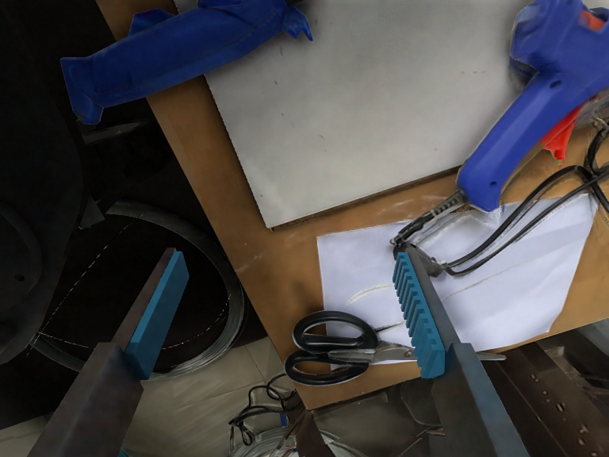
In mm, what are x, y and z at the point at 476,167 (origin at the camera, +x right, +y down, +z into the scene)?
(102, -37, 197)

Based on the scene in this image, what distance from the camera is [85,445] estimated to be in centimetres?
8.2

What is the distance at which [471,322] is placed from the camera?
0.945ft

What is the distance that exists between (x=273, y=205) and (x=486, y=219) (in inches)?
6.07

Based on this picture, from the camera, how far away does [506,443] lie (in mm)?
75

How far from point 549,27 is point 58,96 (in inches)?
9.70

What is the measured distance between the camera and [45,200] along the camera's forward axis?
0.189 meters

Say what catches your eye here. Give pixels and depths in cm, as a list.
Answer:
- dark grey coil (209, 247): 49.6 cm
- black scissors (370, 348): 27.7 cm
- blue glue gun (533, 124): 18.4 cm

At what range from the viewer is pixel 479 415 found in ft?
0.267

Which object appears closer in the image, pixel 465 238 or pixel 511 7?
pixel 511 7

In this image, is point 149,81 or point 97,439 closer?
point 97,439

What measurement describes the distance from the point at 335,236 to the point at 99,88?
0.159 m

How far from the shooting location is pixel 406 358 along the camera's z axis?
294mm

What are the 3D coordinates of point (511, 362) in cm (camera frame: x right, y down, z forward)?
(19.6, 12.7, 31.3)

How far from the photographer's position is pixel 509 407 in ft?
1.062

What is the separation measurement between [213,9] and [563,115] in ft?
0.626

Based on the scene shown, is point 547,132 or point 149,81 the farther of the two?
point 547,132

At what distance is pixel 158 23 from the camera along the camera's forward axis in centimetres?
15.3
